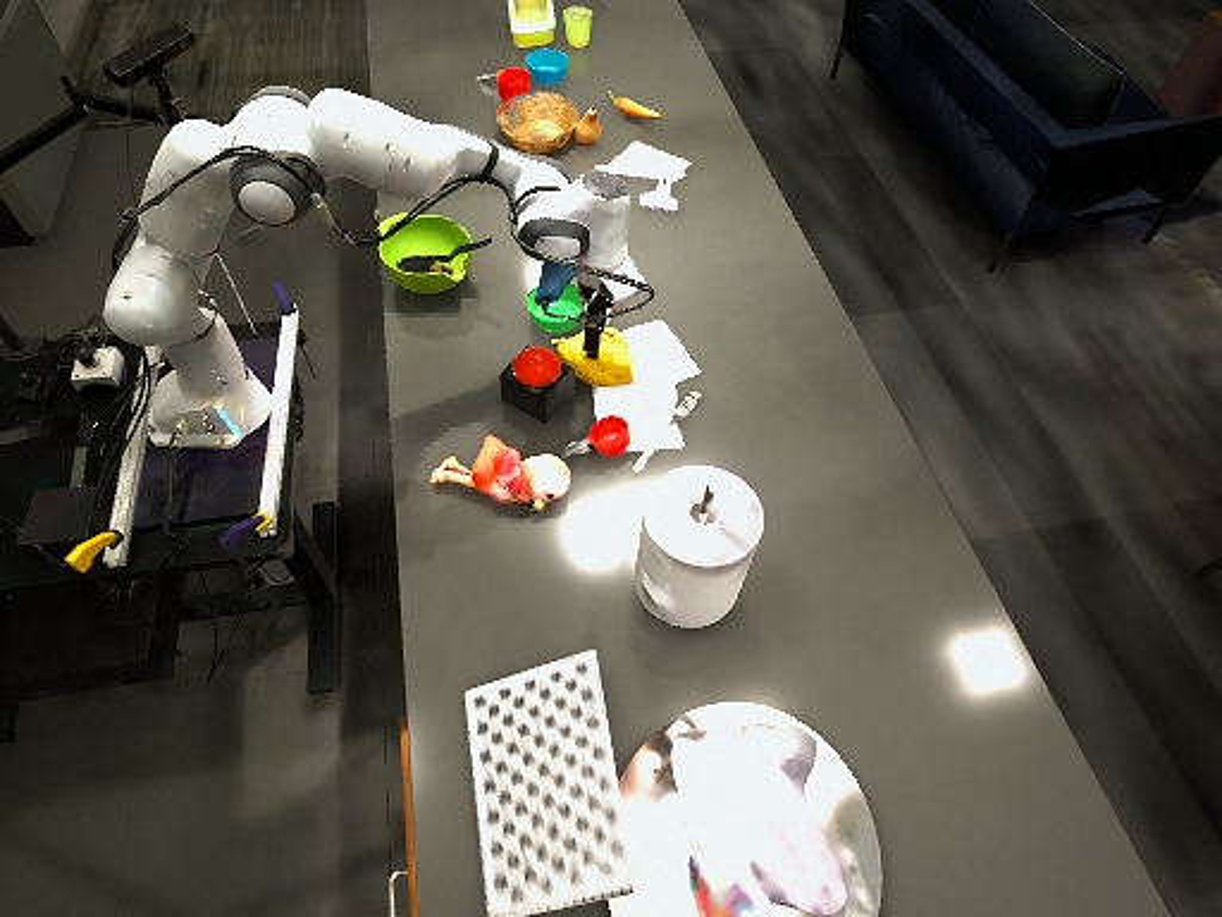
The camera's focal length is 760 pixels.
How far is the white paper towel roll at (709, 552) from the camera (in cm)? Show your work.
Real size ≈ 16.7 cm
Opposite edges: (642, 525), (749, 568)
Size in the image = √((749 - 642)² + (568 - 525)²) = 115 px
Distance from the camera = focal length × real size / size in the image = 760 × 16.7 / 115 = 110.4 cm
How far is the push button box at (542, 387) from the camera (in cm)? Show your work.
Real size ≈ 12.6 cm
Opposite edges: (510, 363), (564, 403)
Size in the image = √((564 - 510)² + (403 - 363)²) = 67 px
Distance from the camera = focal length × real size / size in the image = 760 × 12.6 / 67 = 142.9 cm
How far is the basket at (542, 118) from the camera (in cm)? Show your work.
Real size ≈ 20.1 cm
Opposite edges: (501, 127), (579, 118)
Size in the image = √((579 - 501)² + (127 - 118)²) = 79 px
Distance from the camera = focal length × real size / size in the image = 760 × 20.1 / 79 = 193.4 cm
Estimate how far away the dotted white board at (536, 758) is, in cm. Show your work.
Real size ≈ 30.7 cm
Opposite edges: (522, 672), (562, 909)
Size in the image = √((562 - 522)² + (909 - 672)²) = 240 px
Distance from the camera = focal length × real size / size in the image = 760 × 30.7 / 240 = 97.2 cm
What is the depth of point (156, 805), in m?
1.86
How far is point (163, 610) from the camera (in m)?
1.98
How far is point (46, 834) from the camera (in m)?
1.82
